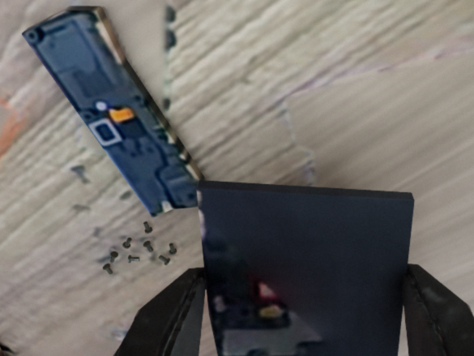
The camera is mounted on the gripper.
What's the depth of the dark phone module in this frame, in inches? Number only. 6.0
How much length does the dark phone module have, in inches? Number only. 2.6
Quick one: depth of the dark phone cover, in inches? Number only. 4.3
